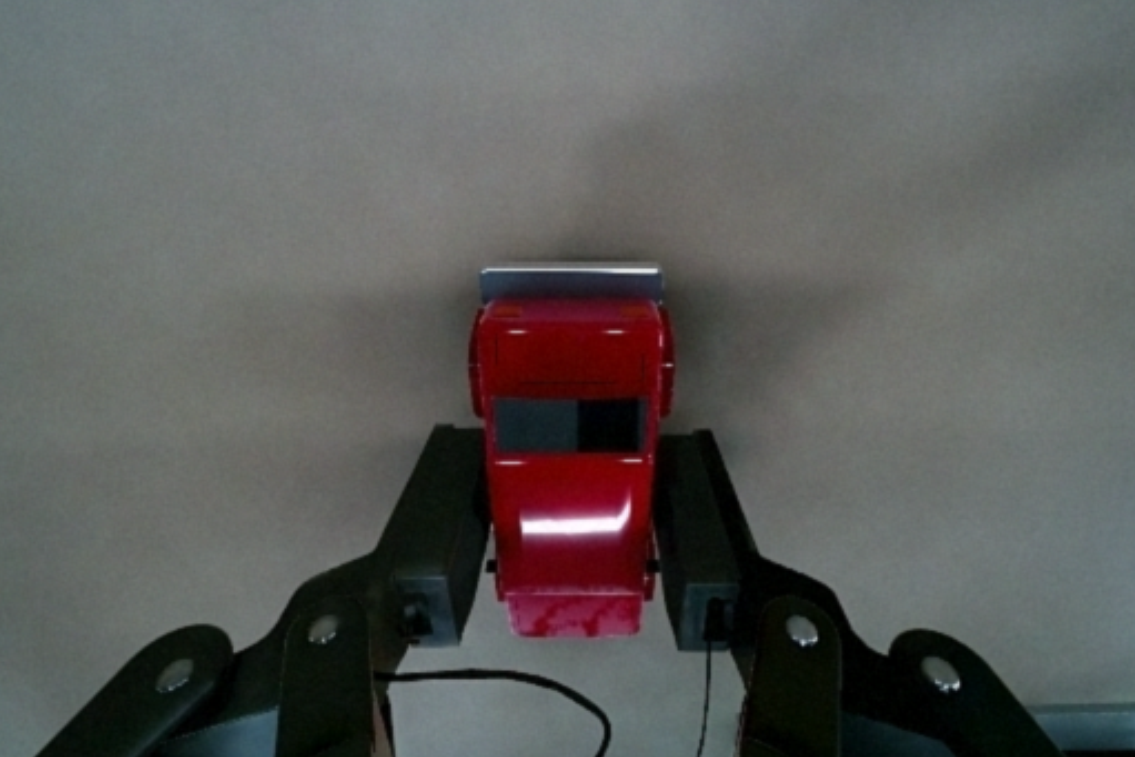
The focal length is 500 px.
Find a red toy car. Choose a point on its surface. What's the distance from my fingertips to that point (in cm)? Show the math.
Where the fingertips would meet: at (574, 451), depth: about 13.9 cm
Red toy car: at (598, 411), depth: about 10.5 cm
Forward = object depth - fingertip depth = 10.5 - 13.9 = -3.4 cm
Right of the fingertips: about 0.6 cm
Down from the fingertips: about -1.7 cm
Straight-line distance = sqrt(forward^2 + right^2 + down^2) = sqrt((-3.4)^2 + 0.6^2 + (-1.7)^2) = 3.8 cm
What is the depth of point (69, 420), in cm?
15.8
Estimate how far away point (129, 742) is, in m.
0.063
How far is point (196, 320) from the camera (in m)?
0.143
